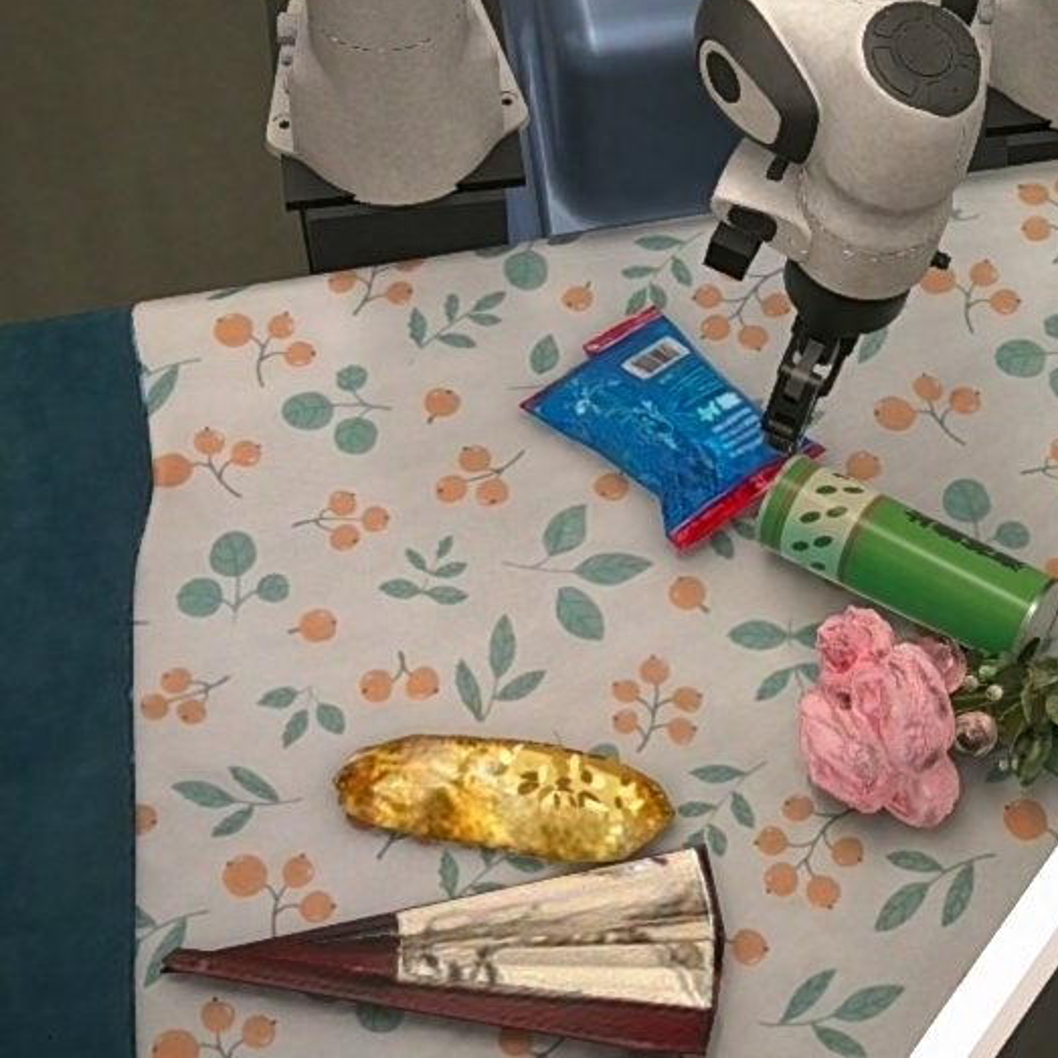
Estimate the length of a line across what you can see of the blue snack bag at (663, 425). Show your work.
True size ≈ 9.8 cm
Edge pixels: (621, 471), (717, 370)
Apparent size = √((717 − 621)² + (471 − 370)²) = 139 px
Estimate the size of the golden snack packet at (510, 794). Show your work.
True size ≈ 20.6 cm
Edge pixels: (344, 764), (667, 823)
Apparent size = √((667 − 344)² + (823 − 764)²) = 328 px
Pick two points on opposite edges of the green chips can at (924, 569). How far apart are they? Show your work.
True size ≈ 20.2 cm
Edge pixels: (767, 493), (1051, 631)
Apparent size = √((1051 − 767)² + (631 − 493)²) = 316 px
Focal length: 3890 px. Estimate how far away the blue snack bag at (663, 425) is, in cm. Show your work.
Distance = focal length × true size / apparent size = 3890 × 9.8 / 139 = 274.3 cm
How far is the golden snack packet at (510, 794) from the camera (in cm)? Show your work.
Distance = focal length × true size / apparent size = 3890 × 20.6 / 328 = 244.3 cm
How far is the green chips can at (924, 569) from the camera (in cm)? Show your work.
Distance = focal length × true size / apparent size = 3890 × 20.2 / 316 = 248.7 cm
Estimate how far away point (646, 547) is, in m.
2.554
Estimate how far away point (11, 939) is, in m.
2.377
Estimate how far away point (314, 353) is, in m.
2.660
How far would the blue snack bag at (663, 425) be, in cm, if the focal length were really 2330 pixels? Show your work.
Distance = focal length × true size / apparent size = 2330 × 9.8 / 139 = 164.3 cm
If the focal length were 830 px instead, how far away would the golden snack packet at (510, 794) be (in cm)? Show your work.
Distance = focal length × true size / apparent size = 830 × 20.6 / 328 = 52.1 cm
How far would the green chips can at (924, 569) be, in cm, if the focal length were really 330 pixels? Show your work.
Distance = focal length × true size / apparent size = 330 × 20.2 / 316 = 21.1 cm
